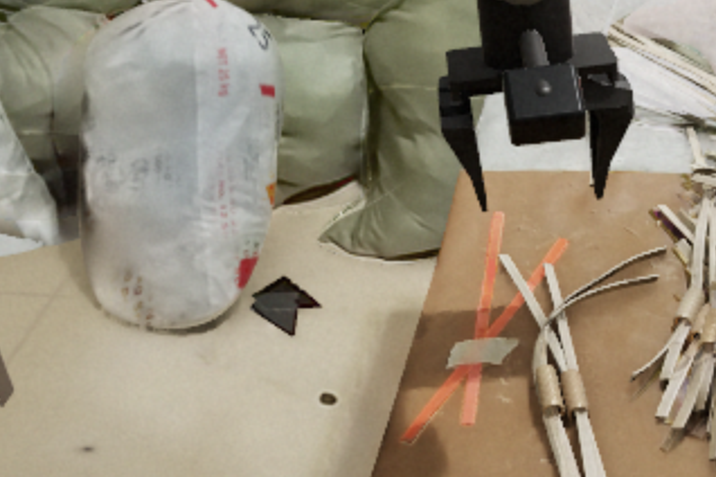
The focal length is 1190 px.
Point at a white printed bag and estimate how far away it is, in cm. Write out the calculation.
Pixel: (179, 212)
Endpoints: (81, 125), (280, 133)
Apparent size = √((280 - 81)² + (133 - 125)²) = 199 px
Real size ≈ 35.0 cm
Distance from the camera = focal length × real size / apparent size = 1190 × 35.0 / 199 = 209.3 cm
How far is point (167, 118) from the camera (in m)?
1.967
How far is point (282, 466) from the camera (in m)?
1.725
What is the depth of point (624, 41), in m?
1.150
